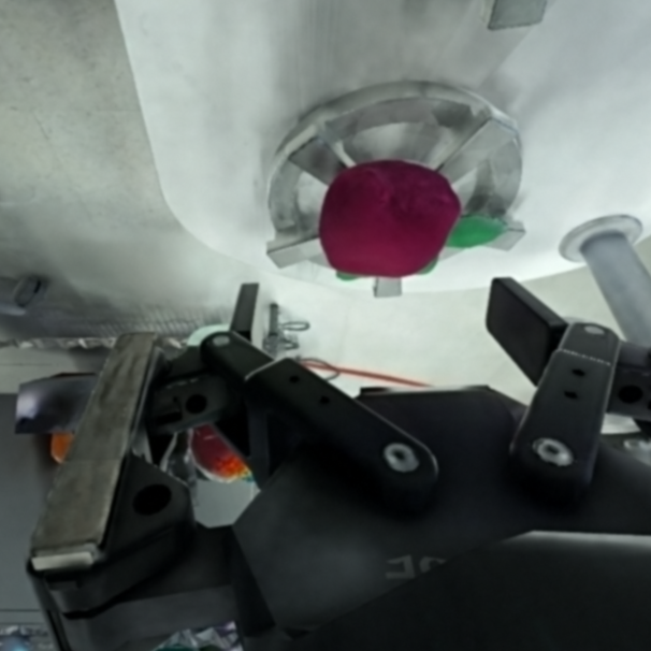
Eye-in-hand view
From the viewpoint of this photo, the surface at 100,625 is 6.9 cm away.
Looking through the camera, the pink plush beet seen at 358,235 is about 15.3 cm away.
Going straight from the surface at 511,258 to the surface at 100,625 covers 28.9 cm.
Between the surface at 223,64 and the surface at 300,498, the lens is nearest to the surface at 300,498.
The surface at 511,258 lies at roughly 29.4 cm from the camera.
